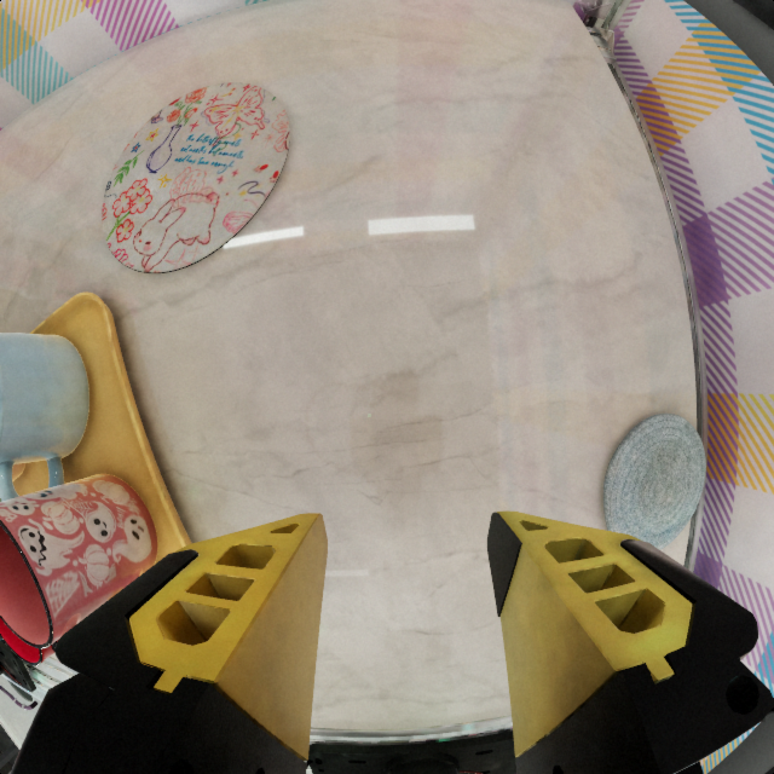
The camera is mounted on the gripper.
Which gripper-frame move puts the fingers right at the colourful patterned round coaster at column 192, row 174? Left 6.3 in / up 5.0 in / forward 8.0 in
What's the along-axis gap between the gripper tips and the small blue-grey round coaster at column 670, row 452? 4.5 in
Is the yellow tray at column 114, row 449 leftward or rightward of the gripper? Left
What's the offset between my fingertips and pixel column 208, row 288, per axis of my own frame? Left 5.2 in / up 1.5 in / forward 6.6 in
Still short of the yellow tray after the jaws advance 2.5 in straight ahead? Yes
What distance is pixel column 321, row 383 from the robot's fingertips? 5.9 in
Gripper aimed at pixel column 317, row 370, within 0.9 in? No
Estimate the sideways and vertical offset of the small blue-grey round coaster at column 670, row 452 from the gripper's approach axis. Right 8.0 in / down 2.5 in
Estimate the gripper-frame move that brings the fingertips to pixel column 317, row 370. Left 2.0 in / down 0.5 in / forward 5.7 in
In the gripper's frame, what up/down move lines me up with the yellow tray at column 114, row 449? Down 2.5 in
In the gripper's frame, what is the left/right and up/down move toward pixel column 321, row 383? Left 1.9 in / down 0.8 in
